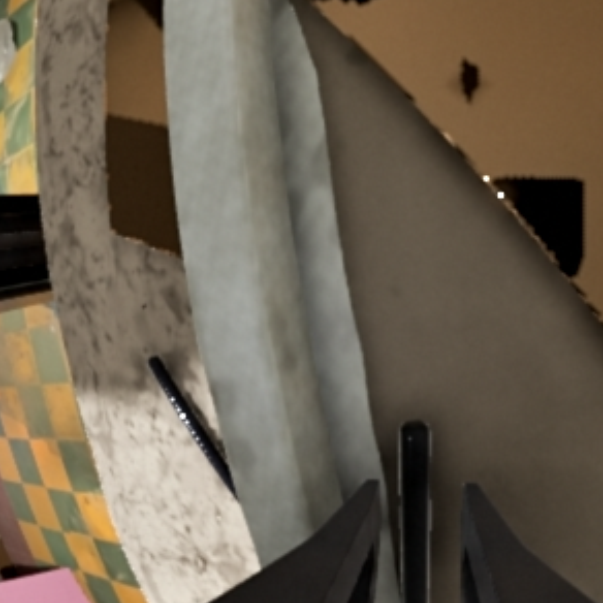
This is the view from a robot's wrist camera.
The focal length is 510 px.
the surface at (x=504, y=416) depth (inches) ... 4.3
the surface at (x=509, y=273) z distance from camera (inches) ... 4.2
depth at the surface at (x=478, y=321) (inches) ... 4.3
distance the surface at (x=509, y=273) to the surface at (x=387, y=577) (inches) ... 3.6
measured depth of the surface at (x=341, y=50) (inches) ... 4.6
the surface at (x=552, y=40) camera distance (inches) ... 3.5
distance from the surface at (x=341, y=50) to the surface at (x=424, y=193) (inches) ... 1.7
